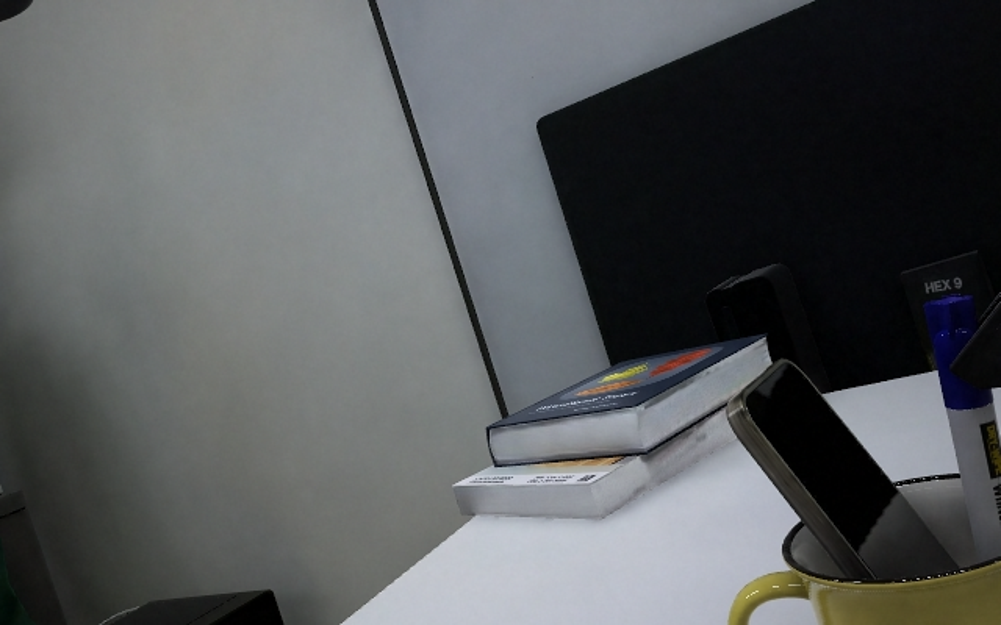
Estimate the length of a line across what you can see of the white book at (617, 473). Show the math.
Physical span ≈ 26.3 cm
Opposite edges: (461, 514), (720, 447)
Span in pixels = √((720 - 461)² + (514 - 447)²) = 268 px
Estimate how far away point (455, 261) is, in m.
1.562
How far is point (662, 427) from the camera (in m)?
0.815
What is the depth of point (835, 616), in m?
0.317
